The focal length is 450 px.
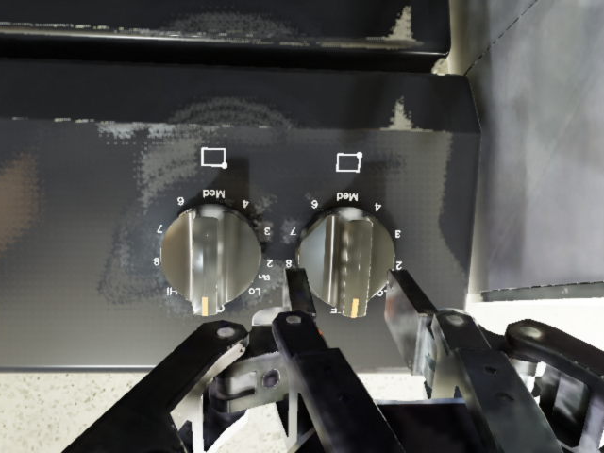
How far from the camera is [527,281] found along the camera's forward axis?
0.226 metres

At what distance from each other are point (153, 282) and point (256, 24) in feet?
0.537

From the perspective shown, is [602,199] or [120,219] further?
[120,219]

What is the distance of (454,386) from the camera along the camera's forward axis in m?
0.104

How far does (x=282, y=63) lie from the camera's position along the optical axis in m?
0.289

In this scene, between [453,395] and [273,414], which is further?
[273,414]

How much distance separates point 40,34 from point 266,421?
315 mm

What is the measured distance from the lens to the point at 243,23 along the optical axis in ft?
0.879

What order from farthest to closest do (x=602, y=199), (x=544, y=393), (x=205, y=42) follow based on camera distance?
(x=205, y=42), (x=602, y=199), (x=544, y=393)

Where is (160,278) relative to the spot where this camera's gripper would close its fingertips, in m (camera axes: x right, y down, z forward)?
(-0.094, 0.003, 0.073)

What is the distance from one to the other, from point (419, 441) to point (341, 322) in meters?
0.173

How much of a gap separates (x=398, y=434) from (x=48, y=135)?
223 mm

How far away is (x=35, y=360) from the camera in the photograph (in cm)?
24.3

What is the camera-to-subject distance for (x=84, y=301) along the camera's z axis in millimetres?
242

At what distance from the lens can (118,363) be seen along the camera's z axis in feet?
0.816

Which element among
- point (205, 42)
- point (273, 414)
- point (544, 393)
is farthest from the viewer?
point (273, 414)

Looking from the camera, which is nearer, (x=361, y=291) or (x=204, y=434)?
(x=204, y=434)

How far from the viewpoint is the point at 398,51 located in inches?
11.03

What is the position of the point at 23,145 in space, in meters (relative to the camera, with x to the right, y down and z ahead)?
(-0.145, -0.042, 0.227)

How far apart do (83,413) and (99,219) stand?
0.198m

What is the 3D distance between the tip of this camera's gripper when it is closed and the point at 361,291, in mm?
49

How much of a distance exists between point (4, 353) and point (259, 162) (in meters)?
0.176

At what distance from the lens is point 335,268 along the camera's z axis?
0.235 meters

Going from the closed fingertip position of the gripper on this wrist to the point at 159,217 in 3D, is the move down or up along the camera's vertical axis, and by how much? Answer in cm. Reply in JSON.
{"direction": "up", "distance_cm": 3.0}

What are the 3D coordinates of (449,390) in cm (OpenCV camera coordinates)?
(3.4, 3.8, 10.7)

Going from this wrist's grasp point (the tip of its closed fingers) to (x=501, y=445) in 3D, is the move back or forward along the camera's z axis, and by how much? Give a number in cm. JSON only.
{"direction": "back", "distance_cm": 9.5}

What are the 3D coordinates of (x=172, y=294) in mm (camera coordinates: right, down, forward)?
(-72, 38, 247)
